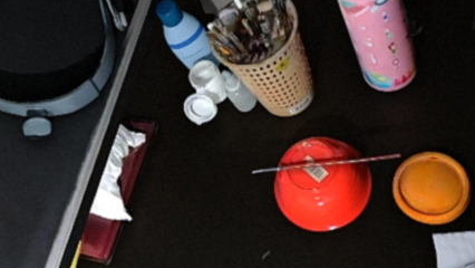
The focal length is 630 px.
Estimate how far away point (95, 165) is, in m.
0.70
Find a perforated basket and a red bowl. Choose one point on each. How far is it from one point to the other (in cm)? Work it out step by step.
Perforated basket: pixel (280, 68), depth ≈ 70.1 cm
Red bowl: pixel (321, 207), depth ≈ 68.3 cm
Offset across the image ≈ 15.7 cm
Depth offset = 70.1 - 68.3 = 1.8 cm
Straight-line distance = √(offset across the image² + depth offset²) = √(15.7² + 1.8²) = 15.8 cm
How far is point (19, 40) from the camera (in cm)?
76.5
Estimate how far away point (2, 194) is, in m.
0.67
